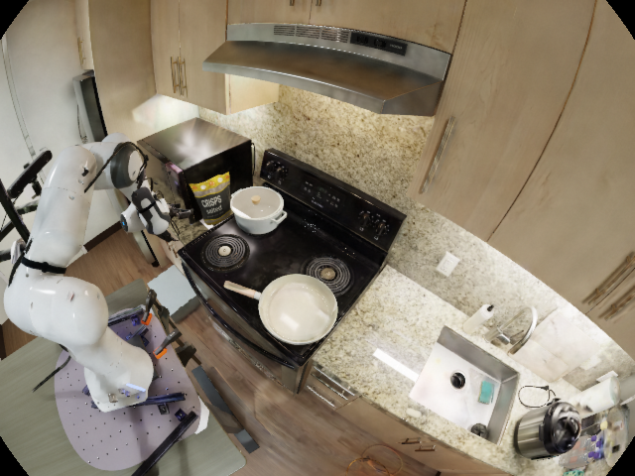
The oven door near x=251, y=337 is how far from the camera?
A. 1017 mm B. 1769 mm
A.
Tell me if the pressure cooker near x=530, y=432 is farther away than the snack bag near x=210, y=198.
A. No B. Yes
A.
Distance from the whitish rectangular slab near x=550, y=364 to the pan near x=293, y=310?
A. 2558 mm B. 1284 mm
B.
